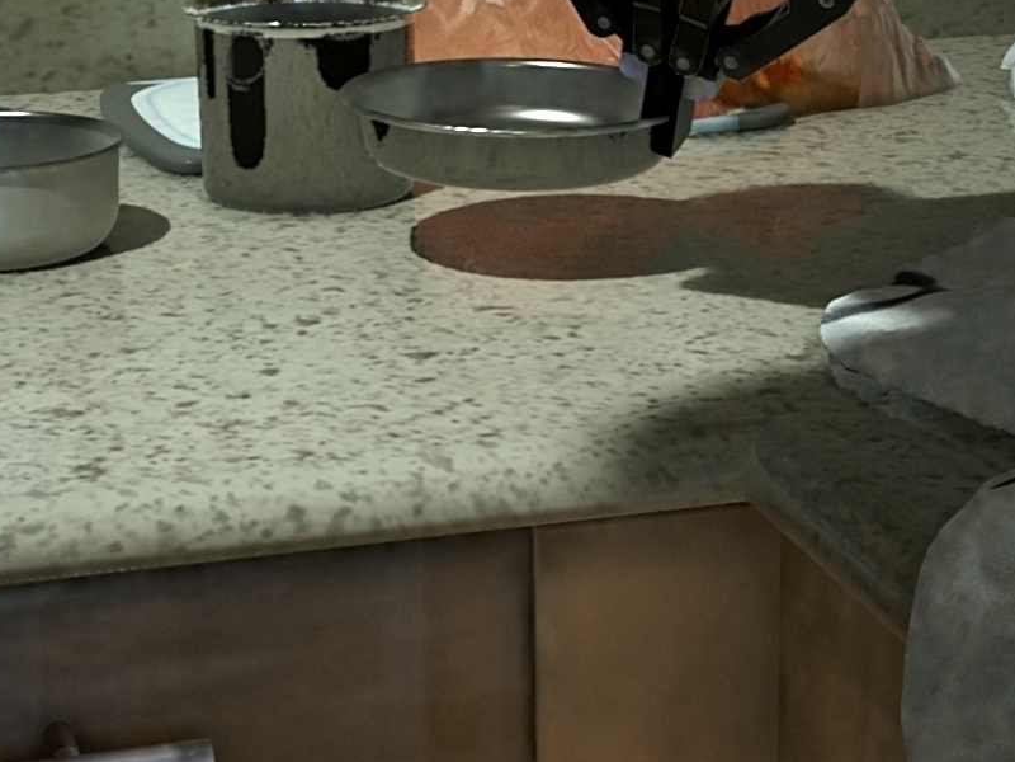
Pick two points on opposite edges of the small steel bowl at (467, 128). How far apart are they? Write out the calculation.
Physical size ≈ 11.3 cm
Edge pixels: (355, 124), (658, 124)
Size in pixels = 658 - 355 = 303 px
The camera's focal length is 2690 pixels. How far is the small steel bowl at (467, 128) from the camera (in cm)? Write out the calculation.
Distance from the camera = focal length * physical size / size in pixels = 2690 * 11.3 / 303 = 100.3 cm
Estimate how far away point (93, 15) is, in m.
1.37
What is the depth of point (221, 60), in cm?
110.2
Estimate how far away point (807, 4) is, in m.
0.94
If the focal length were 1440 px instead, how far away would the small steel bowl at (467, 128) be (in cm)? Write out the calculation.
Distance from the camera = focal length * physical size / size in pixels = 1440 * 11.3 / 303 = 53.7 cm
